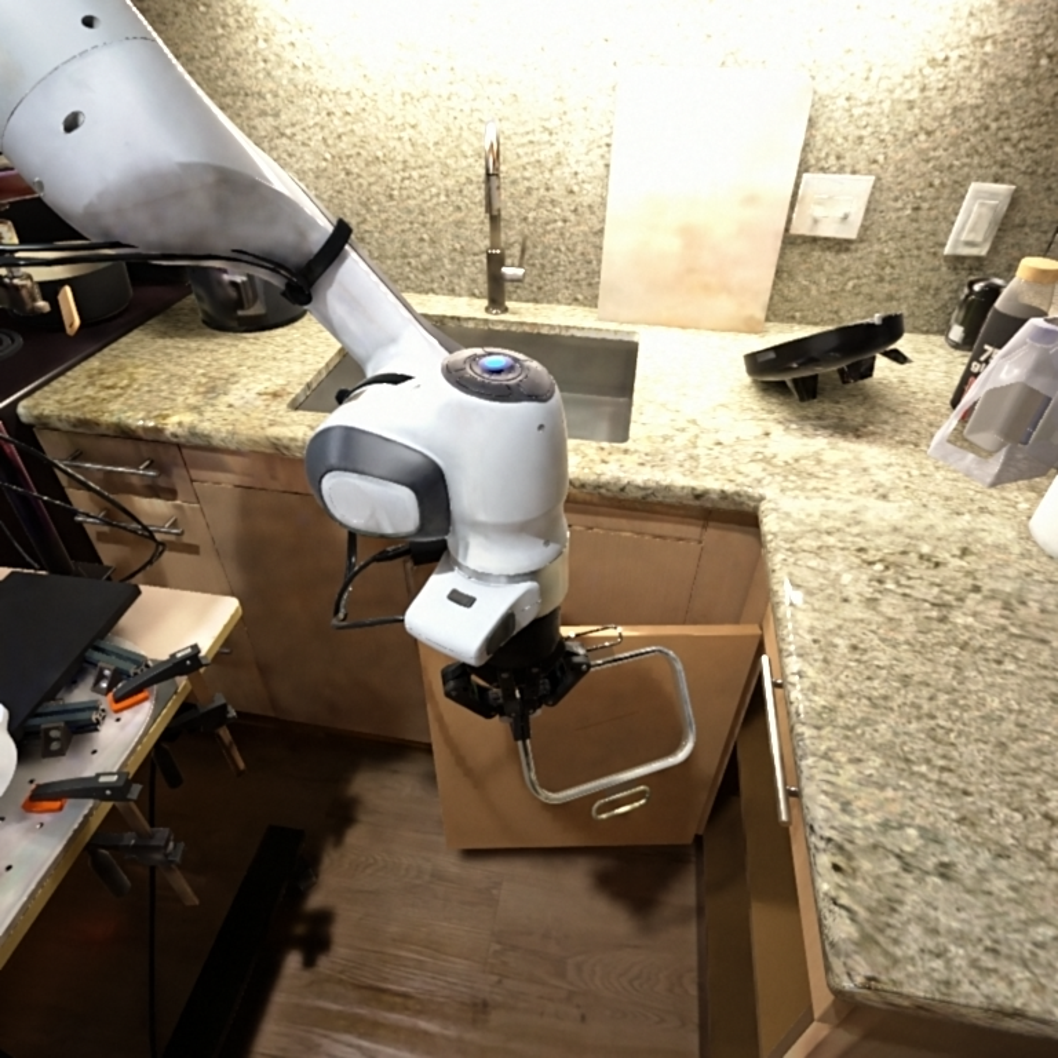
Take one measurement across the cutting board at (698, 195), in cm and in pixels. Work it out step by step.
True size ≈ 31.6 cm
Opposite edges: (609, 188), (789, 204)
Size in the image = √((789 - 609)² + (204 - 188)²) = 181 px
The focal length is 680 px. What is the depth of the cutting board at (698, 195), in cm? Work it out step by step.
Depth = focal length × true size / size in the image = 680 × 31.6 / 181 = 118.7 cm
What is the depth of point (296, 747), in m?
1.554
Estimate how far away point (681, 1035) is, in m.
1.140
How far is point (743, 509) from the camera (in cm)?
90.4
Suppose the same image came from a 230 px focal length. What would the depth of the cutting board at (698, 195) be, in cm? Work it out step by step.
Depth = focal length × true size / size in the image = 230 × 31.6 / 181 = 40.2 cm
